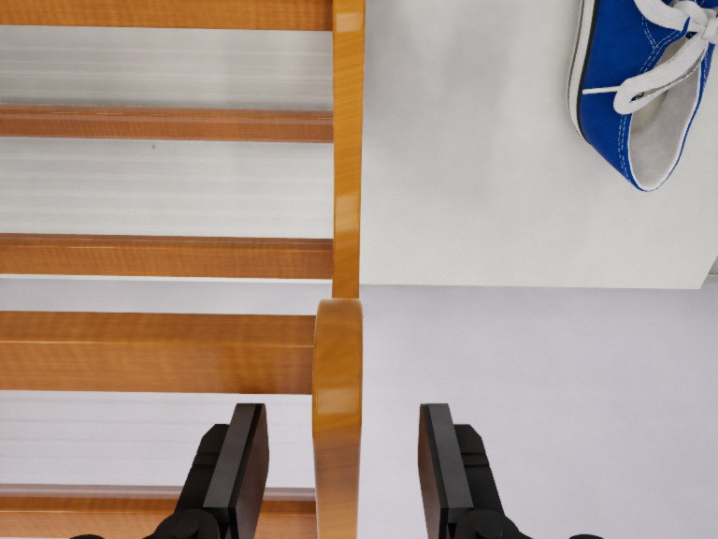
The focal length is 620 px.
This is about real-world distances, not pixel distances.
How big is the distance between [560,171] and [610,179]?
3.9 centimetres

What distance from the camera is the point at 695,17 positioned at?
12.20 inches

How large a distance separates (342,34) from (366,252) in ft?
1.00

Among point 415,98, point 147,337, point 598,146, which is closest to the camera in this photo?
point 147,337

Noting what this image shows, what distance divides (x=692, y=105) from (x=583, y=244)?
16.8cm

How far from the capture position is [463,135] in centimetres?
43.8

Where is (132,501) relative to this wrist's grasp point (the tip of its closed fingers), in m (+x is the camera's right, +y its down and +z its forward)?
(-0.071, 0.032, 0.048)

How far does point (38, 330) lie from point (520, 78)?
0.35 m

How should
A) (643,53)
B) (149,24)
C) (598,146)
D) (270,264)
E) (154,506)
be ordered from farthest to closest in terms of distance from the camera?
(598,146) → (643,53) → (270,264) → (149,24) → (154,506)

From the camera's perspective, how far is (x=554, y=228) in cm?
49.4

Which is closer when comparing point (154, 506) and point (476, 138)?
point (154, 506)

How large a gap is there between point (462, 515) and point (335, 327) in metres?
0.05

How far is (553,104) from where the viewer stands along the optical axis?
422mm

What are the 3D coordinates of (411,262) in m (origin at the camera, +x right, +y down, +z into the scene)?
(0.044, -0.006, 0.519)

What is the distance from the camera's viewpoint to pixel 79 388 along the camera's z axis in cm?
15.5

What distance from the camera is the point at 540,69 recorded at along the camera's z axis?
1.330 ft

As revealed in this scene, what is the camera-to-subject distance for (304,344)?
144 mm

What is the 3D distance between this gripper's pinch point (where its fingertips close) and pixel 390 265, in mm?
369

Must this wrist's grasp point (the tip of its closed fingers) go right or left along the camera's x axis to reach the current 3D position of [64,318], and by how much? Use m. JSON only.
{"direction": "left", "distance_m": 0.066}

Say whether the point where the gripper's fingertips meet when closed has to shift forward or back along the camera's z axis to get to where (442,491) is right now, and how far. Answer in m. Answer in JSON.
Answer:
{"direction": "back", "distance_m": 0.029}

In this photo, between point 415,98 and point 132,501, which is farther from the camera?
point 415,98

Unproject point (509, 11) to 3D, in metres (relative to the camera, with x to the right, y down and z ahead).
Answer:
(0.093, -0.158, 0.381)

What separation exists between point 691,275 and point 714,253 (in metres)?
0.03

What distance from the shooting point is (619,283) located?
1.748 ft

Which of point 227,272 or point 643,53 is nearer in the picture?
point 227,272

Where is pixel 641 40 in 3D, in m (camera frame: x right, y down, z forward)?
(0.154, -0.125, 0.338)

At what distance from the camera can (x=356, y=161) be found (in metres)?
0.25
